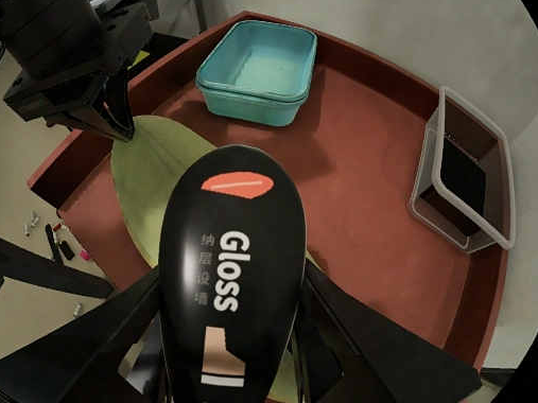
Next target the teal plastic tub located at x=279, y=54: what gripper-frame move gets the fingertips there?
right by 6.4 cm, up by 10.5 cm and forward by 30.9 cm
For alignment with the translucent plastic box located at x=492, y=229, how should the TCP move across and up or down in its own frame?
right by 21.9 cm and down by 1.2 cm
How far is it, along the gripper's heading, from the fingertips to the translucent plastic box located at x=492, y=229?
about 2.3 cm
